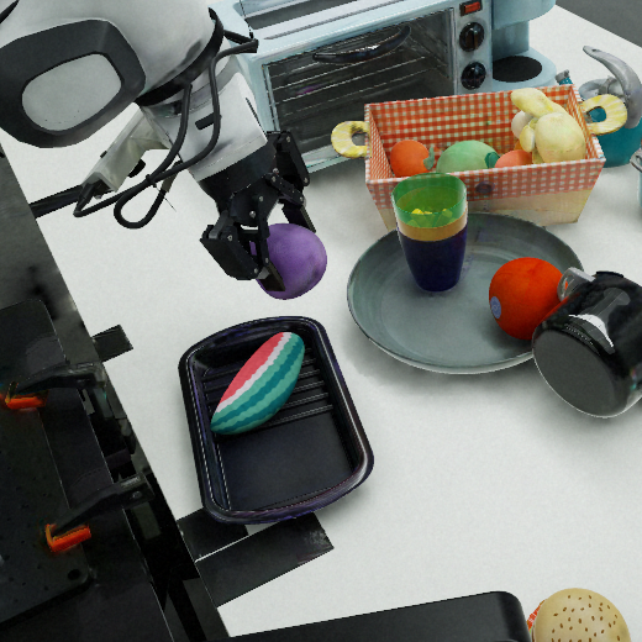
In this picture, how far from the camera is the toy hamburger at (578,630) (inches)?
approximately 23.6 inches
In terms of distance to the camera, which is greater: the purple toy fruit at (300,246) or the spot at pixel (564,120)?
the spot at pixel (564,120)
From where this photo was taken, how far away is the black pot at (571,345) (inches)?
approximately 30.4 inches
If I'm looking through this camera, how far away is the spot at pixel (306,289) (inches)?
approximately 33.4 inches
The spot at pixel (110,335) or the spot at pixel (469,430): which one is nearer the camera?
the spot at pixel (469,430)
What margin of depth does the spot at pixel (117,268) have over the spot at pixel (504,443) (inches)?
approximately 11.2 inches
